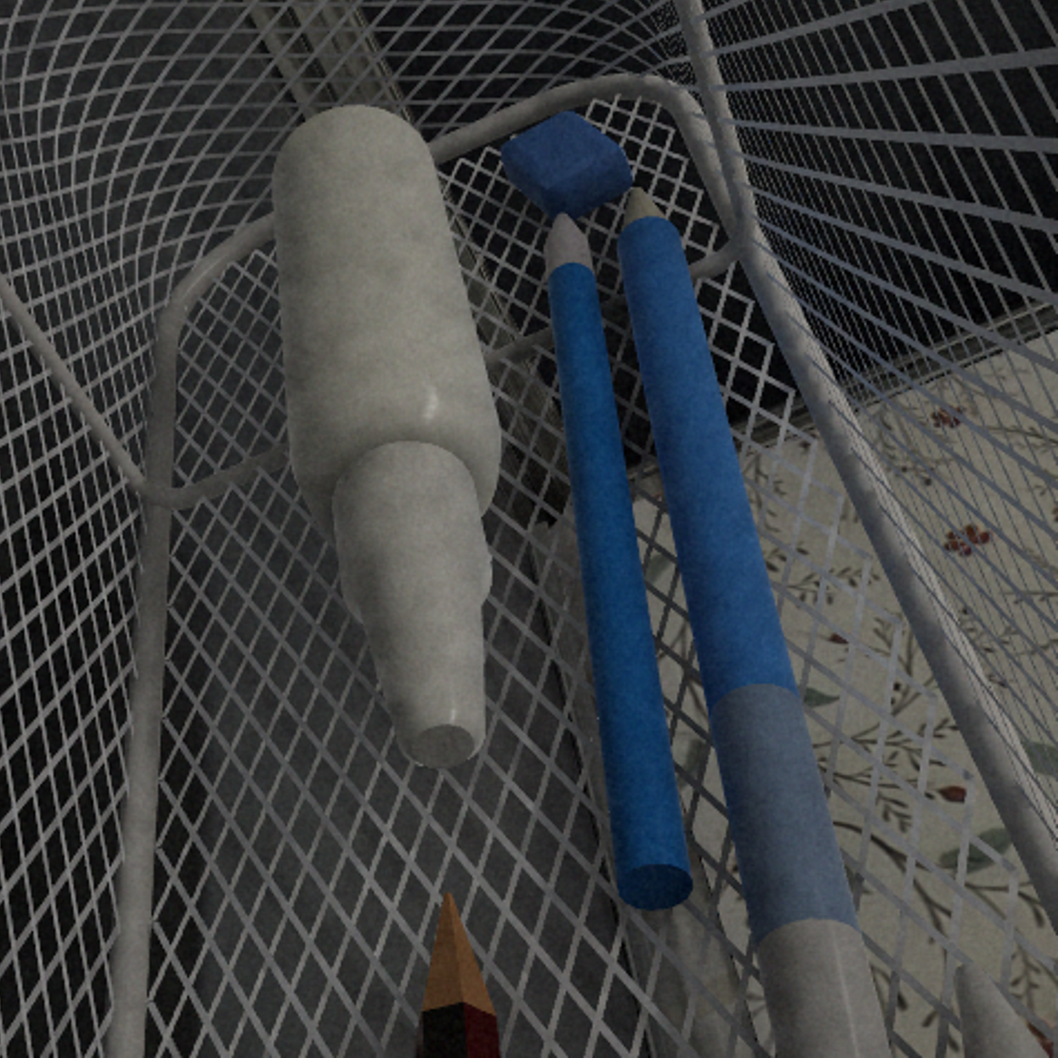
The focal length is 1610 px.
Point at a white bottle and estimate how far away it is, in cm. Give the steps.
Pixel: (359, 328)
Endpoints: (280, 330), (469, 302)
Size in the image = sqrt((469 - 280)^2 + (330 - 302)^2) = 191 px
Physical size: about 2.5 cm
Distance from the camera = focal length * physical size / size in the image = 1610 * 2.5 / 191 = 21.1 cm
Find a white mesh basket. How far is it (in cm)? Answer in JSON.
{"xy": [965, 698], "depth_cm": 14.7}
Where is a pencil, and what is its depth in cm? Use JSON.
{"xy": [448, 1025], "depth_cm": 13.7}
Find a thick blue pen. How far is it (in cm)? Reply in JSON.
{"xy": [731, 580], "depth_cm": 16.2}
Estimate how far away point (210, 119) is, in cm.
53.6
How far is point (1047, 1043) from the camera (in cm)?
47.8
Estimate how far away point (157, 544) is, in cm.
22.7
